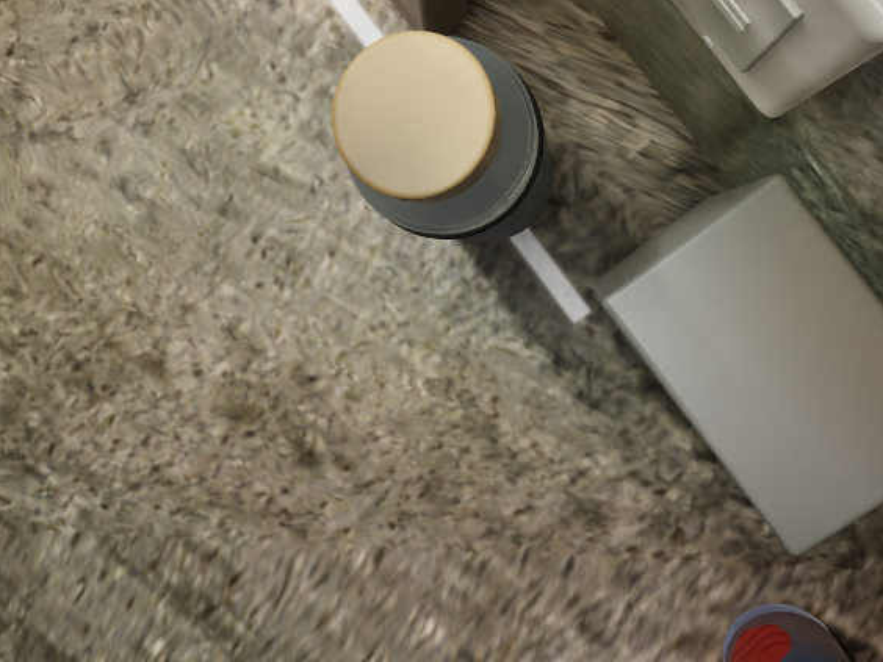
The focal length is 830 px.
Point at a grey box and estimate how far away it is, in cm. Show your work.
Position in the image: (705, 298)
Edges: (694, 428), (874, 291)
Apparent size = √((874 - 694)² + (428 - 291)²) = 226 px
True size ≈ 7.7 cm
Distance = focal length × true size / apparent size = 830 × 7.7 / 226 = 28.3 cm
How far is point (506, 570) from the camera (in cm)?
46.7
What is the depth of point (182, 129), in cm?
48.8
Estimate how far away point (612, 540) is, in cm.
45.5
